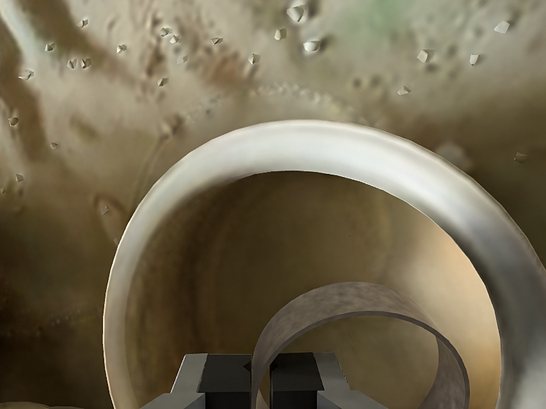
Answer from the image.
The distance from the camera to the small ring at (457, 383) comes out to 0.083 m.
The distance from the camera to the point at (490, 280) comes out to 0.090 m.
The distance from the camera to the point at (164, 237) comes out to 0.127 m.
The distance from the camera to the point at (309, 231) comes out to 0.162 m.
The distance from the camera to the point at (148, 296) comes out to 0.133 m.
